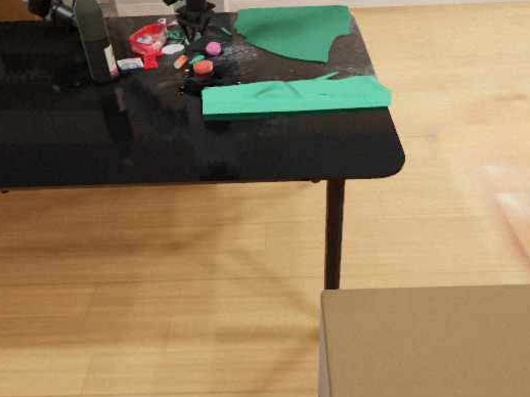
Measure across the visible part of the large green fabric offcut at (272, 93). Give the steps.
Physical size ≈ 46.4 cm
Edge pixels: (202, 97), (385, 87)
Size in the image = √((385 - 202)² + (97 - 87)²) = 183 px
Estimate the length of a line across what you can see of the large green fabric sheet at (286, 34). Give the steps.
Physical size ≈ 33.1 cm
Edge pixels: (244, 36), (351, 32)
Size in the image = √((351 - 244)² + (36 - 32)²) = 107 px
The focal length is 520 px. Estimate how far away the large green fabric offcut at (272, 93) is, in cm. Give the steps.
Depth = focal length × physical size / size in the image = 520 × 46.4 / 183 = 131.8 cm
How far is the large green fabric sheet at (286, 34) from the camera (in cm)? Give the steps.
Depth = focal length × physical size / size in the image = 520 × 33.1 / 107 = 160.9 cm
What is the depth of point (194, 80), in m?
1.40
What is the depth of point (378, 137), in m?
1.15
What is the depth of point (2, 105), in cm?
133.6
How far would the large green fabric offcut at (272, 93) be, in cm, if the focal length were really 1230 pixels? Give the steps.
Depth = focal length × physical size / size in the image = 1230 × 46.4 / 183 = 311.9 cm
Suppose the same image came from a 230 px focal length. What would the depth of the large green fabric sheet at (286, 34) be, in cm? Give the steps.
Depth = focal length × physical size / size in the image = 230 × 33.1 / 107 = 71.1 cm
